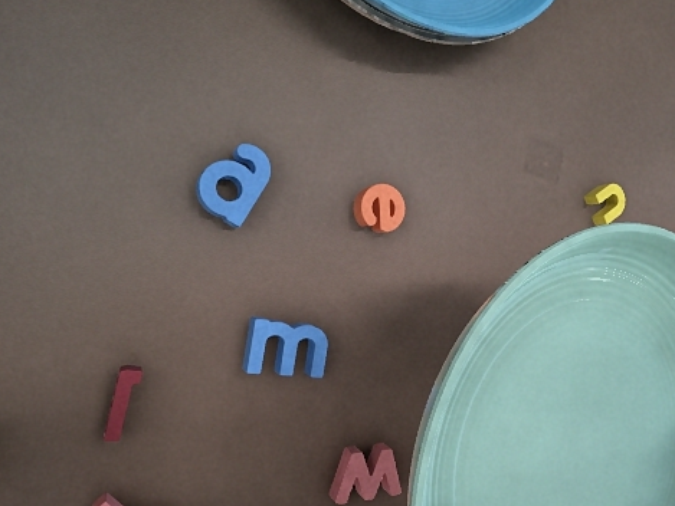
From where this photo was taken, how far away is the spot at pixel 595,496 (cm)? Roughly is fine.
~21 centimeters

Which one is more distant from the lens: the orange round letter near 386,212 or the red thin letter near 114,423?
The orange round letter

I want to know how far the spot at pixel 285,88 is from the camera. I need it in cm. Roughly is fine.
~27 centimeters

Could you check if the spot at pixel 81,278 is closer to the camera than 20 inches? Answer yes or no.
Yes

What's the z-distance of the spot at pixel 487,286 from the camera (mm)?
~307 millimeters

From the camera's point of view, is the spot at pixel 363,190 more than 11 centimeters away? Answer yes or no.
Yes

